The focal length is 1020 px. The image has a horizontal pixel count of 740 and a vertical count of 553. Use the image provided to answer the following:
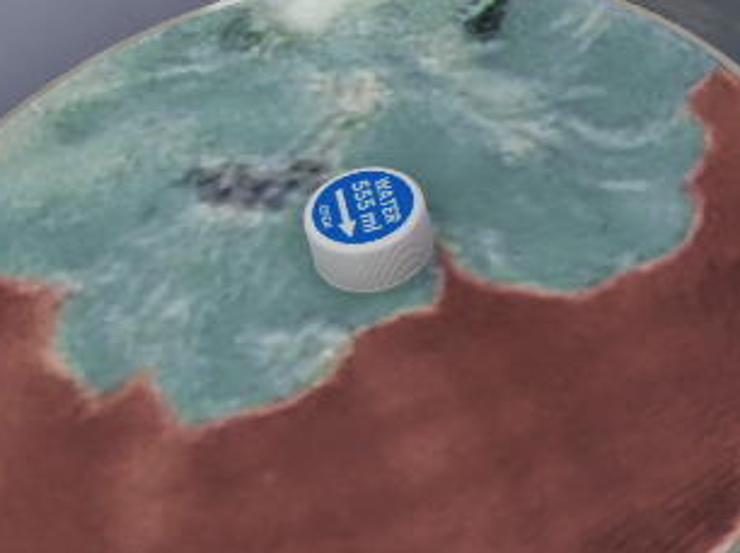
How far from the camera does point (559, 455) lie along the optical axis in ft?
0.67

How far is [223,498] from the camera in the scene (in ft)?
0.69

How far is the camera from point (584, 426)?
20.7cm

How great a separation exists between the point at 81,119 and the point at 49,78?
58mm

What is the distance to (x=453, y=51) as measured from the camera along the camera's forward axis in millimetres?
287

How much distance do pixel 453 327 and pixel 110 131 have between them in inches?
4.78

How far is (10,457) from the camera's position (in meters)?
0.22

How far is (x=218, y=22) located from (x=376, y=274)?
0.358 feet

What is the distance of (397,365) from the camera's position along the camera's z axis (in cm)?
22.7

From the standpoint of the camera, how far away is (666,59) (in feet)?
0.84

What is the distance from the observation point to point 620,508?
0.609ft

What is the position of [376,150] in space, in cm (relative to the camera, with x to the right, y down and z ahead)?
(0.2, -3.4, 27.7)

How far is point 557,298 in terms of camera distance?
0.759 feet

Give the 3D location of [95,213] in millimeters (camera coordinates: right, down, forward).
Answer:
(-75, -17, 276)

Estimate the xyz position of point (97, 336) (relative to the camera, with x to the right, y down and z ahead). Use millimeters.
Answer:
(-67, 15, 249)

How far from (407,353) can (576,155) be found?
71mm
